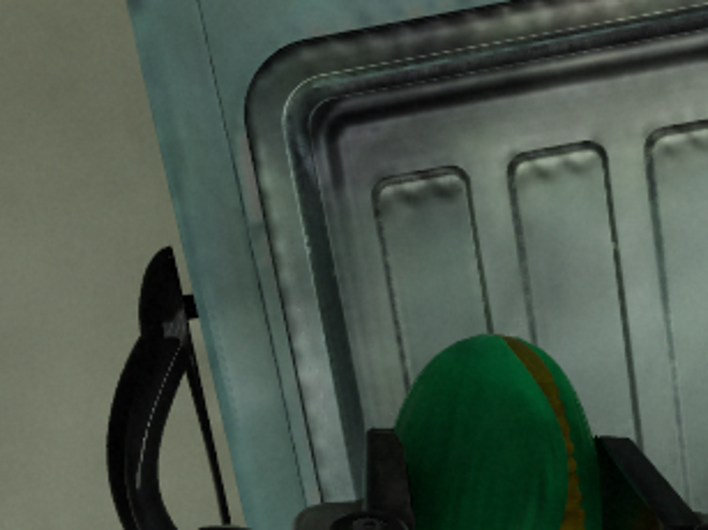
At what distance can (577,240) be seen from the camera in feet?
0.69

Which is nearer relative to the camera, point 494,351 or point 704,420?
point 494,351

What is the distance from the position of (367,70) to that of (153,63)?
52 mm

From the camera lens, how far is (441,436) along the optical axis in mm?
148

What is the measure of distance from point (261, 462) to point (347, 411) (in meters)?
0.03

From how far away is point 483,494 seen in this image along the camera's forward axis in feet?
0.47

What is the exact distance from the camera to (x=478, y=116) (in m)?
0.21

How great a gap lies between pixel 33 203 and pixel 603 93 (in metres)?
0.30

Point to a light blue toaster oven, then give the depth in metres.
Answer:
(201,88), 0.196 metres

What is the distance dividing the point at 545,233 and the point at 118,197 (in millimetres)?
256

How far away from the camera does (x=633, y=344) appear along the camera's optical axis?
0.22 meters

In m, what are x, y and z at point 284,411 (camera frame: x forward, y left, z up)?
(0.215, 0.018, -0.038)

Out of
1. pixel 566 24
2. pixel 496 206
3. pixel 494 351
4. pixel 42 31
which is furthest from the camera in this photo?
pixel 42 31

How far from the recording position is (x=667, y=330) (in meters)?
0.22

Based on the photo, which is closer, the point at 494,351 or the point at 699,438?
the point at 494,351

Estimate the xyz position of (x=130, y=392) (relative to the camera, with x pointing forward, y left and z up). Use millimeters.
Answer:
(228, 62, -35)

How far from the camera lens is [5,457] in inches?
17.10

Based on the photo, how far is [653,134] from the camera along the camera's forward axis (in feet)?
0.68
